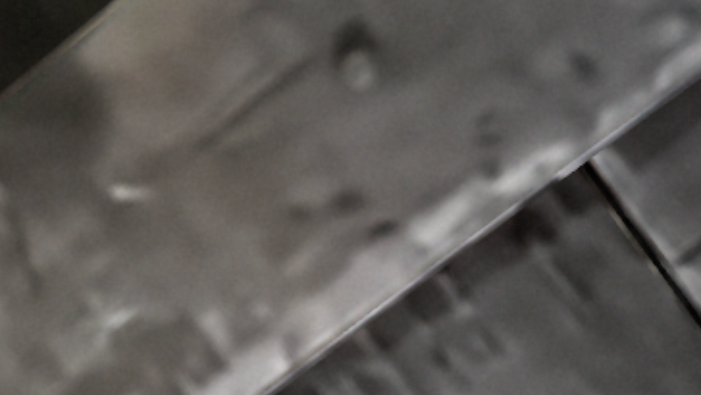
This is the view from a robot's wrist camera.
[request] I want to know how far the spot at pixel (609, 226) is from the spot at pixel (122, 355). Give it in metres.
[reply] 0.09 meters
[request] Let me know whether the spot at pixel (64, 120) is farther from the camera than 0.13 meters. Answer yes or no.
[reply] Yes
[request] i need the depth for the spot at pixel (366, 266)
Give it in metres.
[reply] 0.19 meters
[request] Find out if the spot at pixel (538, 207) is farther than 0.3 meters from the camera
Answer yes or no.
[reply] No
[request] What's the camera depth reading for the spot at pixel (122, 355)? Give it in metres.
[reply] 0.19 meters
